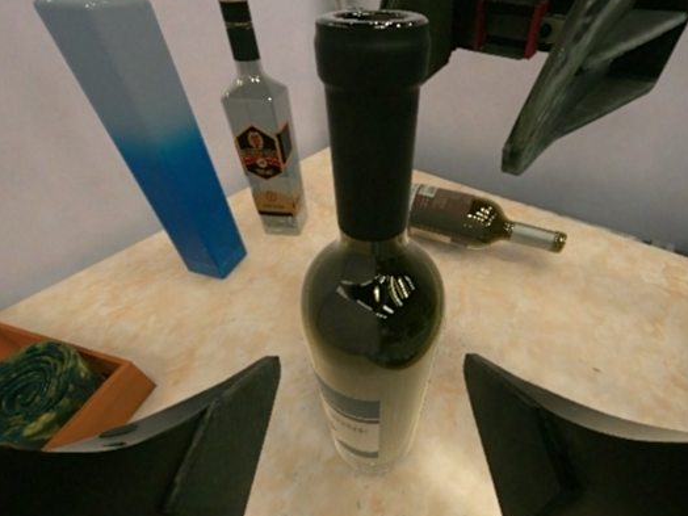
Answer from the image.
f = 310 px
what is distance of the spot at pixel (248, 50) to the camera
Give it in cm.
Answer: 37.1 cm.
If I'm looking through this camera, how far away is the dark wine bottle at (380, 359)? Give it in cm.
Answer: 12.6 cm.
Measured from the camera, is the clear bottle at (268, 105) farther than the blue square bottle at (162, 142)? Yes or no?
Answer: Yes.
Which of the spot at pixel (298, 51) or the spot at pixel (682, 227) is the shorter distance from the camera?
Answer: The spot at pixel (682, 227).
